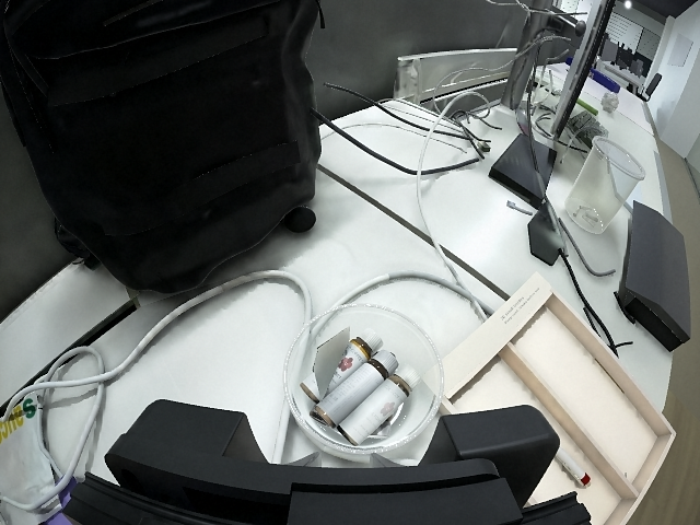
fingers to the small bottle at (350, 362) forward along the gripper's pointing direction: 11 cm.
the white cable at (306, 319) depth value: 29 cm.
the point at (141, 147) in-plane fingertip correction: 19 cm left, 17 cm up.
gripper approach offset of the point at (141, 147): 14 cm.
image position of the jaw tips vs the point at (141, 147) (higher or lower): Lower.
